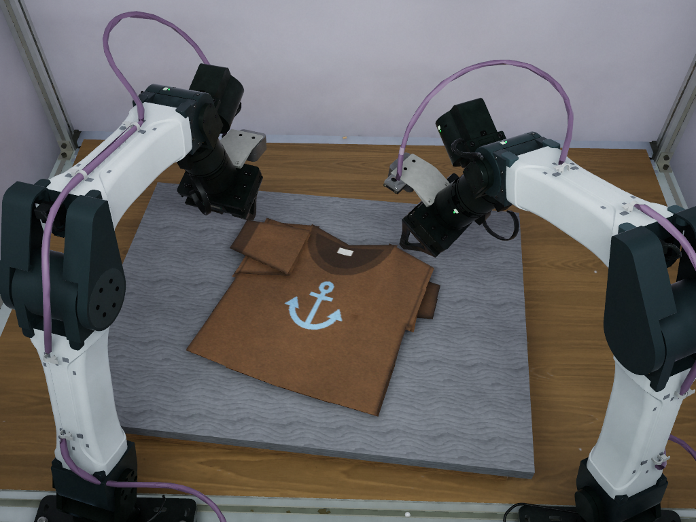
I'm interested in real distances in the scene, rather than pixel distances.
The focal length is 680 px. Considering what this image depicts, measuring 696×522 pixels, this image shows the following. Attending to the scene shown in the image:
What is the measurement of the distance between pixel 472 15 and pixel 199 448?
826 millimetres

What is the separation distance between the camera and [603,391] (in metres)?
0.99

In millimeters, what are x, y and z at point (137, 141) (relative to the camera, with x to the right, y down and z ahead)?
(-212, -121, 684)

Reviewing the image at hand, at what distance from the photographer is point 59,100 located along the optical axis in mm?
1314

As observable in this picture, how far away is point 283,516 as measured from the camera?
875mm

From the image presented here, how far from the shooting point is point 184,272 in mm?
1024

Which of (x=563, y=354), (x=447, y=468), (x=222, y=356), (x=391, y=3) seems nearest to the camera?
(x=447, y=468)

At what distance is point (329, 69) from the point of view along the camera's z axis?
1254mm

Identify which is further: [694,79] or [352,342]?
[694,79]

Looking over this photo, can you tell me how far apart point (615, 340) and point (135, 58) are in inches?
39.42

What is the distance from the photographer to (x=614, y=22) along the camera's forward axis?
1.16 m

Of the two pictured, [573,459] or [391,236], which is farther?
[391,236]

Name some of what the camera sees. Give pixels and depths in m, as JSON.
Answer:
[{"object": "brown shirt", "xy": [316, 340], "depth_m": 0.934}]

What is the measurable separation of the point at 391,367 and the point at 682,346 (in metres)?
0.41

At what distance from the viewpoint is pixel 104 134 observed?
1.38 m

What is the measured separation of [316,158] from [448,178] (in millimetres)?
449

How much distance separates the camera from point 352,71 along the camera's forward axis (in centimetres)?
125.6

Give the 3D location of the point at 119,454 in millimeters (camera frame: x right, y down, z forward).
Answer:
(-254, 215, 756)
